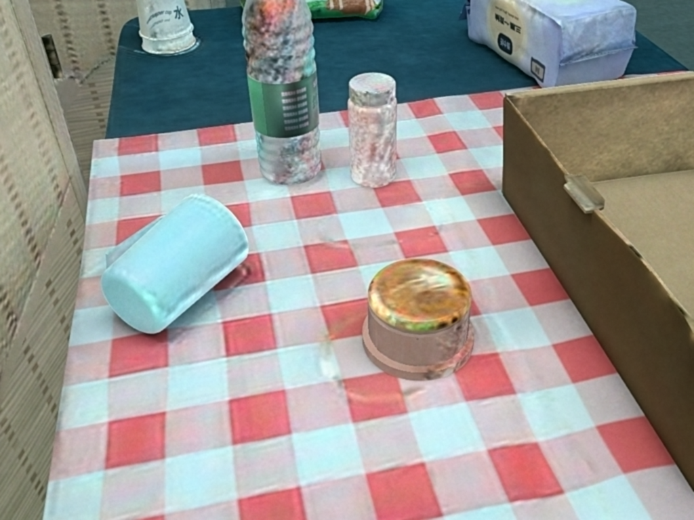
the cylindrical container located at (373,141) further from lens than the light blue mug located at (148,285)
(yes/no)

yes

Straight-line distance, the cylindrical container located at (373,141) to the bottle located at (278,126)? A rough figure will do.

Close to 9 cm.

Looking at this photo, what's the depth of the bottle located at (278,126)? A rough figure will do.

68 cm, roughly.

Camera distance of the jar located at (426,363)? A rough figure will do.

It's 52 cm away.

what depth is the spot at (520,232) at
A rough figure will do.

About 65 cm.

How far does the camera sit from the spot at (191,15)? A rough figure will do.

111 cm or so.

